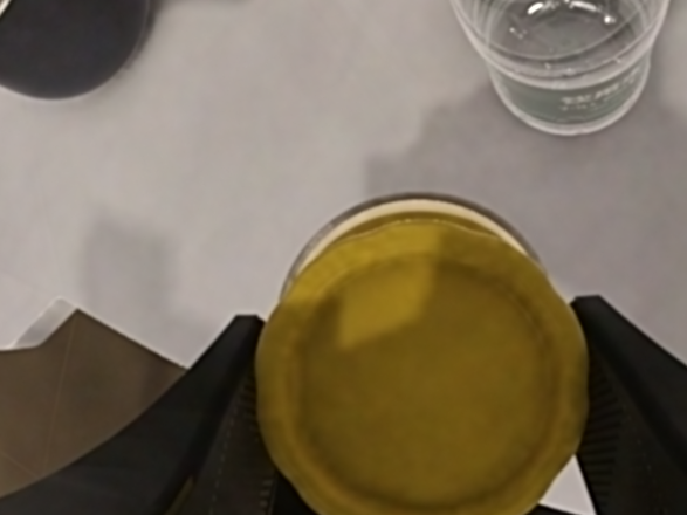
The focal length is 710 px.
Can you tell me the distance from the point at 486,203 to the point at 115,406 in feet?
3.630

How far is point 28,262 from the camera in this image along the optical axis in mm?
346

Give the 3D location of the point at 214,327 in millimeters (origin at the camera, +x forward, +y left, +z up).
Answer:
(308, 56, -31)

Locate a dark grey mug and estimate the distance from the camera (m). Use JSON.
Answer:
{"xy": [13, 11], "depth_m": 0.247}

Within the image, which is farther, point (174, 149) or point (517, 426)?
point (174, 149)

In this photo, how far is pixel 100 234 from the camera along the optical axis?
330mm

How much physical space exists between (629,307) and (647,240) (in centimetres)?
2.6

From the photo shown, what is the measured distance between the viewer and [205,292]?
310mm

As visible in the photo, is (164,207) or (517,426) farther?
(164,207)

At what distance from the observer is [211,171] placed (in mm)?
309

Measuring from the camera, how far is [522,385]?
10.1 centimetres

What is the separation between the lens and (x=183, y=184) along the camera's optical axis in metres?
0.314

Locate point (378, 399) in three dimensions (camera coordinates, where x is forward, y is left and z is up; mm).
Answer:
(104, -5, -21)

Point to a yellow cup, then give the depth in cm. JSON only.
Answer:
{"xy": [412, 365], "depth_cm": 10.3}

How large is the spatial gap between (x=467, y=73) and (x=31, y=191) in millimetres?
229

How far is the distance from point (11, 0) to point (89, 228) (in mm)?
122

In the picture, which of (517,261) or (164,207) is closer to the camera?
(517,261)

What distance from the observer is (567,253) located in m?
0.258

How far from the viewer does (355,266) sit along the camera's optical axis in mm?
101
